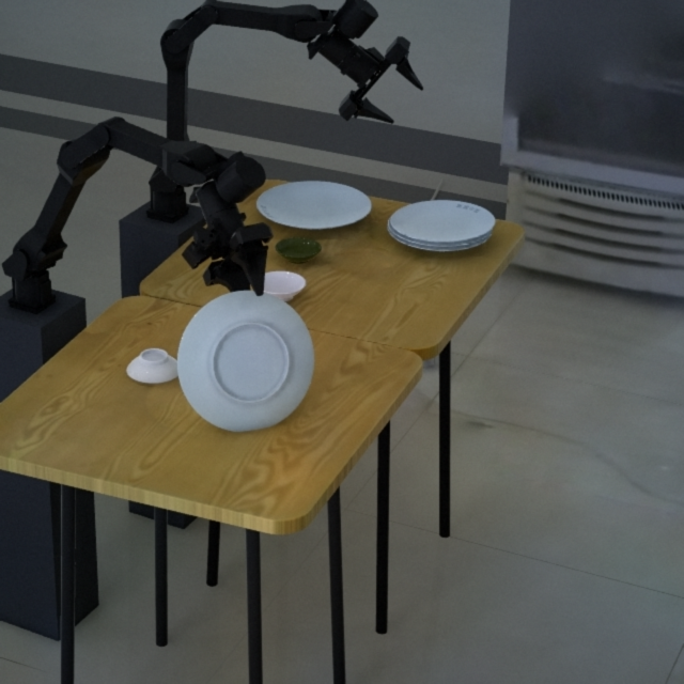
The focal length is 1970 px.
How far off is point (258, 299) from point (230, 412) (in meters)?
0.188

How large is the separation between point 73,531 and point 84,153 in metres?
0.638

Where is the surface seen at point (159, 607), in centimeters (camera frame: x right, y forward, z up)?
(-35.2, 380.2, -51.3)

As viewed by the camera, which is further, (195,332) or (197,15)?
(197,15)

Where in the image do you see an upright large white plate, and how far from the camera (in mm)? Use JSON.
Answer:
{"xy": [309, 196], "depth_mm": 4033}

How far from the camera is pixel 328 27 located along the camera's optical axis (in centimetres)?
370.6

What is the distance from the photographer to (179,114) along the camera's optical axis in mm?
3844

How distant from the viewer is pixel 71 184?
3.390 m

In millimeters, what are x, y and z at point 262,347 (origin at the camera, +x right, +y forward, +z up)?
(-129, 3197, -10)

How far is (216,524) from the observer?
396.8cm

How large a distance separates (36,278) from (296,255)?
20.62 inches

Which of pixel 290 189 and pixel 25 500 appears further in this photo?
pixel 290 189

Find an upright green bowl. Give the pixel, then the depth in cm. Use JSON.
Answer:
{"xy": [301, 246], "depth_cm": 381.8}

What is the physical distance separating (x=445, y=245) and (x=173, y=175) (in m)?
0.768

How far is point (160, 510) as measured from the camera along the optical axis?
368.4 centimetres

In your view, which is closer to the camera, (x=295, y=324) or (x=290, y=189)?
(x=295, y=324)

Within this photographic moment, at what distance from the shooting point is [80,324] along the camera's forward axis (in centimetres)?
364.2

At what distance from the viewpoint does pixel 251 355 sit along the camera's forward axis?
10.473ft

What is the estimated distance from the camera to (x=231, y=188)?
3.145 m
